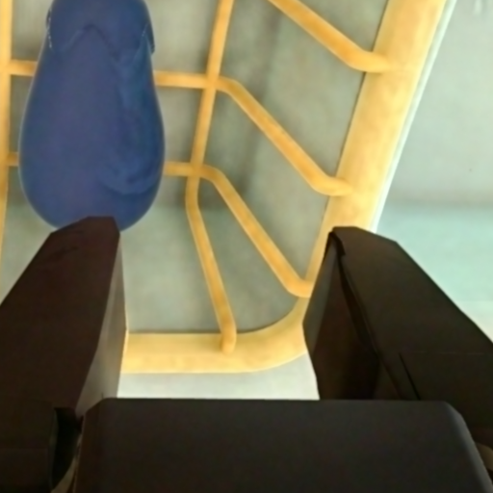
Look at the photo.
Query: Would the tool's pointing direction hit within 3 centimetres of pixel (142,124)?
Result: Yep.
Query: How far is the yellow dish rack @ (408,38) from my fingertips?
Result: 5.2 centimetres.
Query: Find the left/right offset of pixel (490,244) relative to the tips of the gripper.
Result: 8.4 centimetres to the right.
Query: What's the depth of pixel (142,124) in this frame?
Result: 15.2 centimetres.
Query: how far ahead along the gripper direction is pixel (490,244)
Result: 6.5 centimetres.
